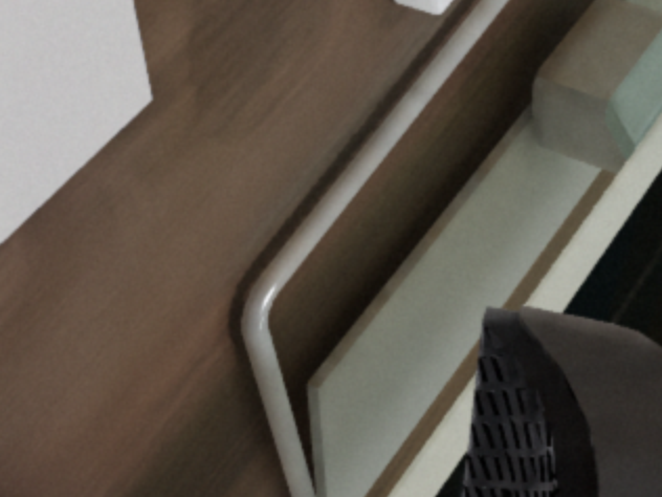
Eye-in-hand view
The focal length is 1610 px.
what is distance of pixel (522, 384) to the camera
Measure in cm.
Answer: 10.7
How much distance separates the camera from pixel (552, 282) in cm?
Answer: 56.2
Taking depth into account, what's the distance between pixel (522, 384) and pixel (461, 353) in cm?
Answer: 63.9
